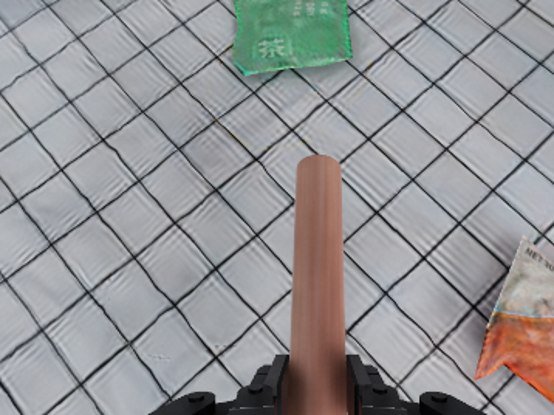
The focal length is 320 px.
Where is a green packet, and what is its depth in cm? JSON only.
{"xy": [316, 34], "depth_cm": 26.0}
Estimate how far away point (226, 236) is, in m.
0.237
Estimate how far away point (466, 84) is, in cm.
26.6
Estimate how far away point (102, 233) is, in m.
0.238
